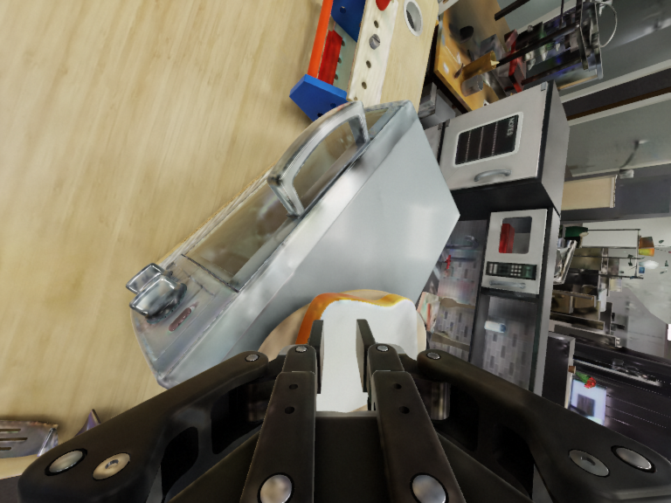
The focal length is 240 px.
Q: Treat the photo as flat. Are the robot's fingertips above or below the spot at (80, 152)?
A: below
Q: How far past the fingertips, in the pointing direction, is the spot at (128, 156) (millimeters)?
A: 193
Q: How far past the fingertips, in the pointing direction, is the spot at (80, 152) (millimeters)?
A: 166
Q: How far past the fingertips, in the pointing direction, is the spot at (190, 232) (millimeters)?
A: 233
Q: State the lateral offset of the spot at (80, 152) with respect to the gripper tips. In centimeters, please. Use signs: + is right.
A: -32.2
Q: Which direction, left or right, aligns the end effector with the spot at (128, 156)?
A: left
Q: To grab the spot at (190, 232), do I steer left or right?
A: left
